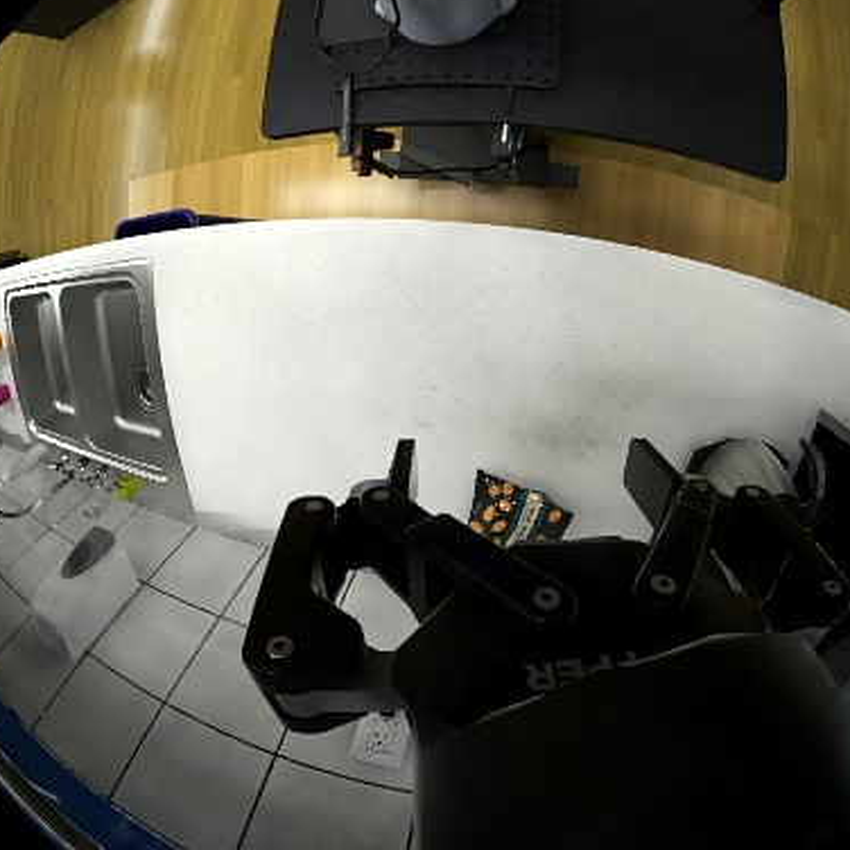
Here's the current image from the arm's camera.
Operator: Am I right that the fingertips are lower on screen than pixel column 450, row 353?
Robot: yes
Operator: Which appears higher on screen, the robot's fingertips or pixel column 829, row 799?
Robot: the robot's fingertips
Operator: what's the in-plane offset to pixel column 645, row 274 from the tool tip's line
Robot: right 22.7 cm, then up 6.7 cm
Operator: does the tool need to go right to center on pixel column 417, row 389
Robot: no
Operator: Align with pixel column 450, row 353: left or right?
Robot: left
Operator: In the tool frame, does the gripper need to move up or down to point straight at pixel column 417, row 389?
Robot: down
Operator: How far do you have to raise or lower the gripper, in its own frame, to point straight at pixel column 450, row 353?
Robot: down 5.4 cm
